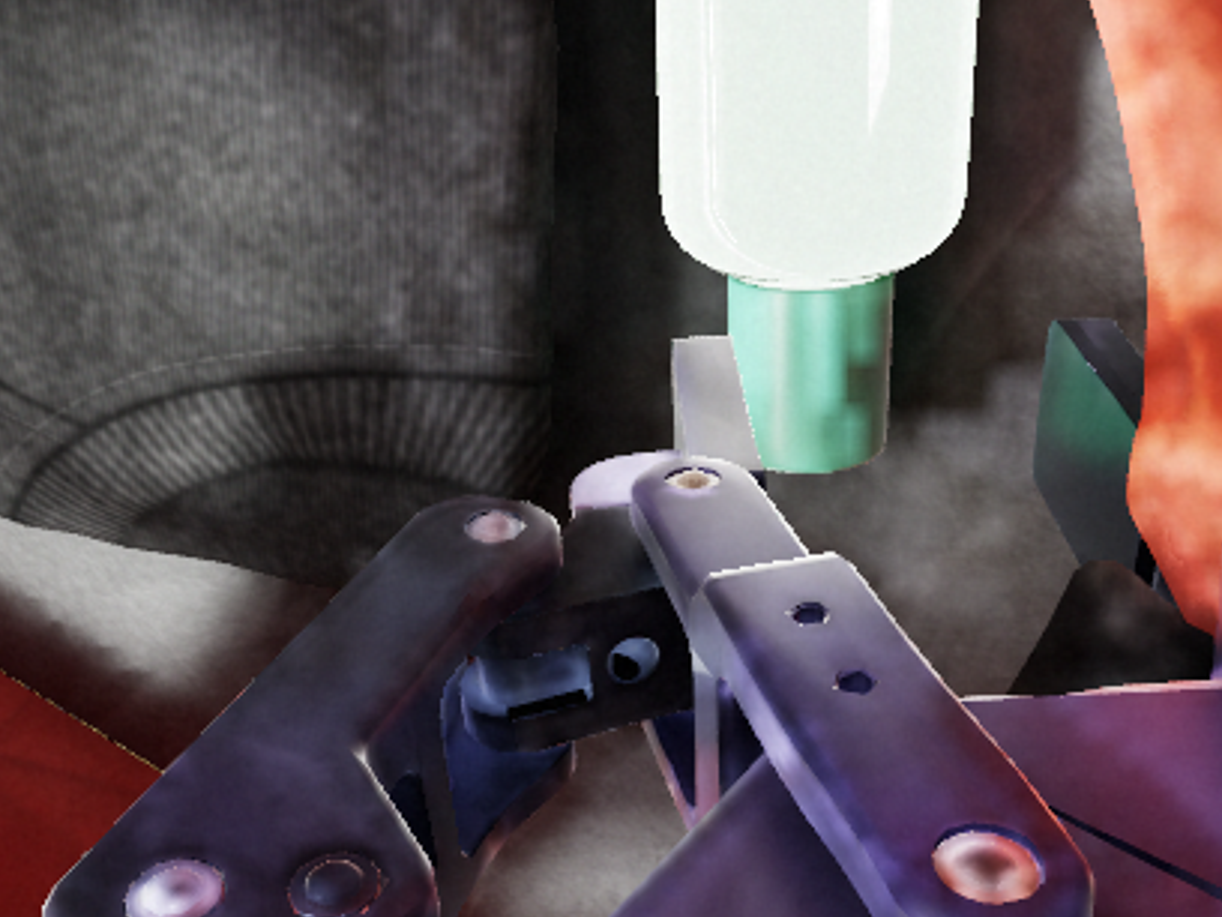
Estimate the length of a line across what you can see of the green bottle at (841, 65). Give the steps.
Physical size: about 3.8 cm
Endpoints: (658, 65), (973, 65)
Size in pixels = 973 - 658 = 315 px
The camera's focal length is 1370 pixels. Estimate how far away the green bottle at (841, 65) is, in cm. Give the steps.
Distance = focal length * physical size / size in pixels = 1370 * 3.8 / 315 = 16.5 cm
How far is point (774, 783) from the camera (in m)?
0.094
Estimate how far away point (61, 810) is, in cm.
26.4
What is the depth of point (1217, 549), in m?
0.113
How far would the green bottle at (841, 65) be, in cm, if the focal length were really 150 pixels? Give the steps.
Distance = focal length * physical size / size in pixels = 150 * 3.8 / 315 = 1.8 cm
